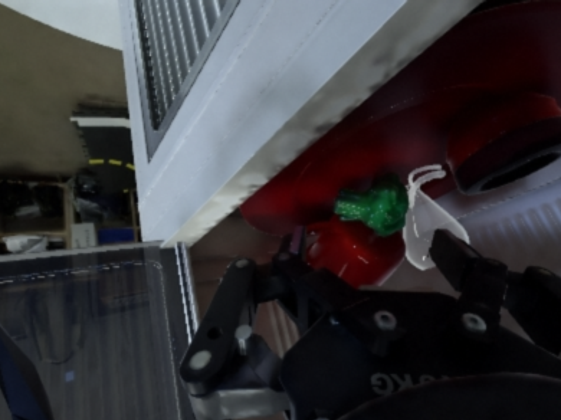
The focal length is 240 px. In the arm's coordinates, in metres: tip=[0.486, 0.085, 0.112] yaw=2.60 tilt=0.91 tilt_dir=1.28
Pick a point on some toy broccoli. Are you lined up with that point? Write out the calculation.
Toy broccoli: pixel (386, 220)
Spot straight below the gripper: (340, 167)
Error right in the picture ≈ 0.024 m
Error up in the picture ≈ -0.018 m
Picture right, in the arm's axes = (cos(yaw), sin(yaw)) = (cos(2.60), sin(2.60)) = (-0.857, 0.516)
Picture up, in the arm's axes = (-sin(yaw), cos(yaw)) = (-0.516, -0.857)
Move = error right * picture right + error up * picture up = 0.024 * (-0.857, 0.516) + (-0.018) * (-0.516, -0.857) = (-0.011, 0.028) m
New position = tip + move = (0.486, 0.085) + (-0.011, 0.028) = (0.475, 0.113) m
Length of the move = sqrt((-0.011)^2 + 0.028^2) = 0.030 m
Lined up (within 0.02 m)? 0.030 >= 0.02, so no
